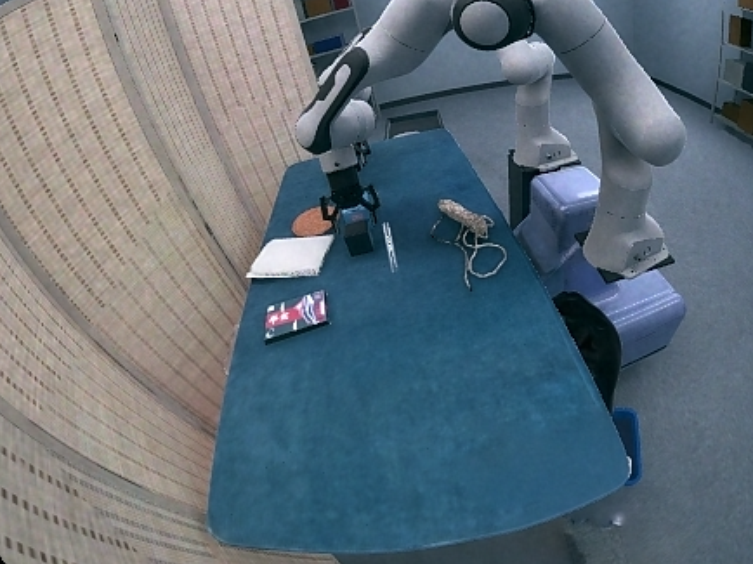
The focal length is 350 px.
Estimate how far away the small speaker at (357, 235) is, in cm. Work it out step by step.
Physical span: about 8.6 cm
Edge pixels: (354, 222), (362, 255)
Span in the image = sqrt((362 - 354)^2 + (255 - 222)^2) = 34 px
Depth = focal length * physical span / span in the image = 350 * 8.6 / 34 = 88.5 cm
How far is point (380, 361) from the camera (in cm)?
64.3
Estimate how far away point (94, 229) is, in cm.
64.5
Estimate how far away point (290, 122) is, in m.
1.378
